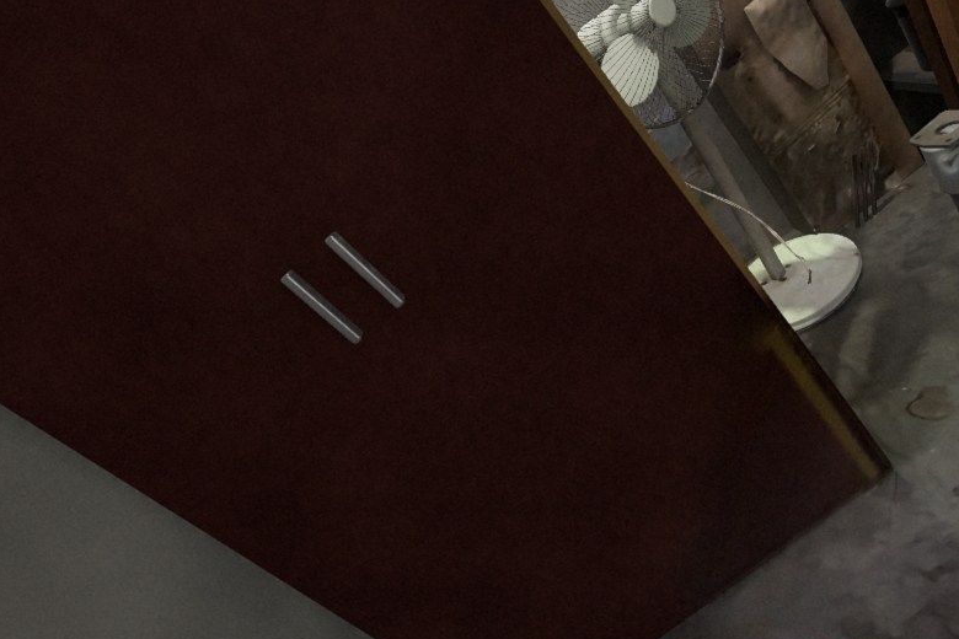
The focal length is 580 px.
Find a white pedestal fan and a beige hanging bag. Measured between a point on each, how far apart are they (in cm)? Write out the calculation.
White pedestal fan: pixel (801, 301), depth ≈ 153.7 cm
Beige hanging bag: pixel (785, 3), depth ≈ 141.5 cm
Gap across the image ≈ 73.7 cm
Depth gap = 153.7 − 141.5 = 12.2 cm
Total distance = √(gap across the image² + depth gap²) = √(73.7² + 12.2²) = 74.7 cm
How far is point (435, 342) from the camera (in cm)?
84.8
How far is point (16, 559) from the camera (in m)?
0.720
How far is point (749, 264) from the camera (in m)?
1.829
